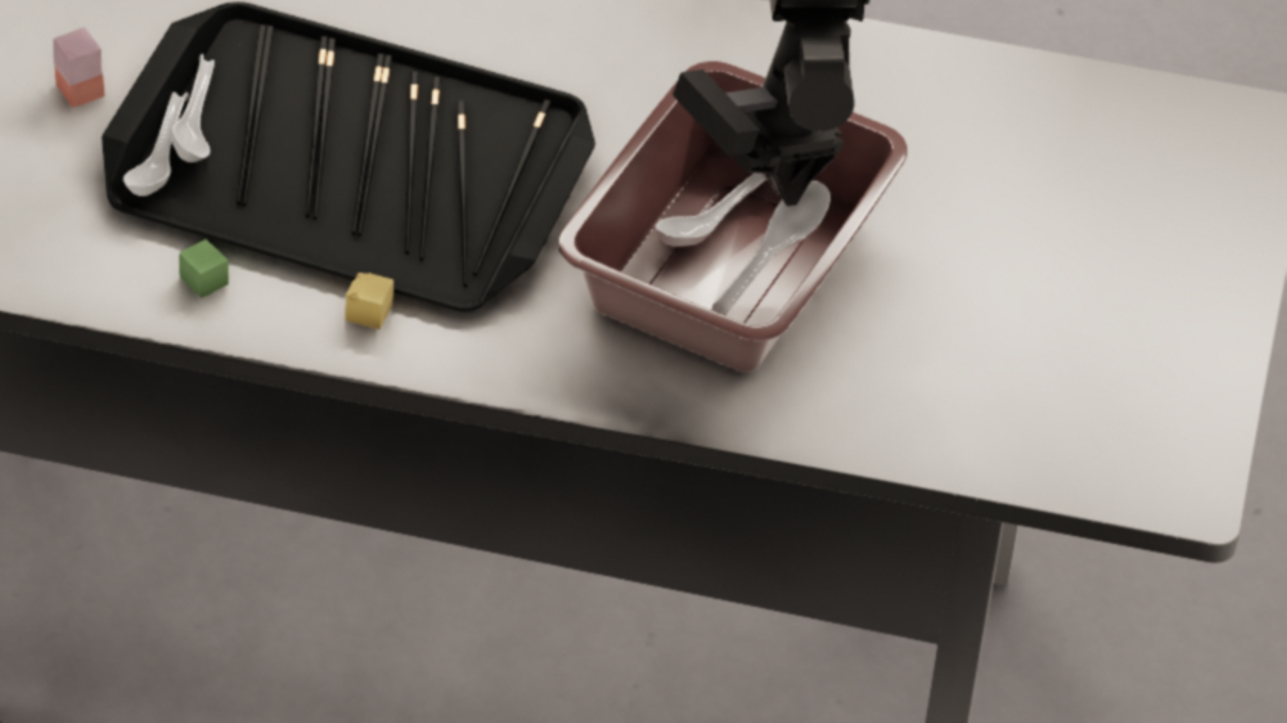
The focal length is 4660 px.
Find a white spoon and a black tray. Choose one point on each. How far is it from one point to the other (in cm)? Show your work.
White spoon: at (812, 201), depth: about 422.2 cm
Black tray: at (492, 126), depth: about 438.0 cm
Offset in the image plane: about 29.9 cm
Depth offset = 438.0 - 422.2 = 15.8 cm
Total distance = sqrt(offset in the image plane^2 + depth offset^2) = sqrt(29.9^2 + 15.8^2) = 33.8 cm
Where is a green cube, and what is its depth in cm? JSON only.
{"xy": [204, 256], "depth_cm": 421.1}
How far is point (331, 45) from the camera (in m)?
4.44
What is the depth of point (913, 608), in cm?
432.9
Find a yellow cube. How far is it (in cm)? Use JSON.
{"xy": [366, 294], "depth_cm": 418.4}
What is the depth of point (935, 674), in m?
4.37
